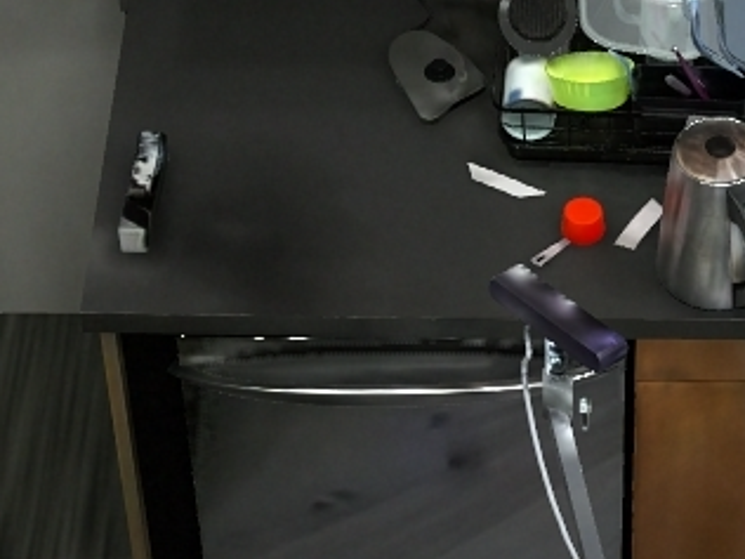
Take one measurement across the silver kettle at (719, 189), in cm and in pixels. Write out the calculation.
True span ≈ 25.2 cm
Endpoints: (719, 118), (719, 311)
Span in the image = 311 - 118 = 193 px
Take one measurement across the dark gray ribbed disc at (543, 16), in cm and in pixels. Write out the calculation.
True span ≈ 10.4 cm
Endpoints: (497, 9), (575, 21)
Span in the image = sqrt((575 - 497)^2 + (21 - 9)^2) = 79 px
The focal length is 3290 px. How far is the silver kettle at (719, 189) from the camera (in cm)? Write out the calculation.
Distance = focal length * true span / span in the image = 3290 * 25.2 / 193 = 429.6 cm
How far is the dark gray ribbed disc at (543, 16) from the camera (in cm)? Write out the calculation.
Distance = focal length * true span / span in the image = 3290 * 10.4 / 79 = 433.1 cm
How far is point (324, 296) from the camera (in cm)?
418.4
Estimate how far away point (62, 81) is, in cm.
493.4
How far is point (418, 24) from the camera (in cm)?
455.5
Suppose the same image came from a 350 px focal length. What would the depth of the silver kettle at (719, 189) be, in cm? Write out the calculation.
Distance = focal length * true span / span in the image = 350 * 25.2 / 193 = 45.7 cm
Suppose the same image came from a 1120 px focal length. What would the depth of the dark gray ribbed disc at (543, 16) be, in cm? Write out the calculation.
Distance = focal length * true span / span in the image = 1120 * 10.4 / 79 = 147.4 cm
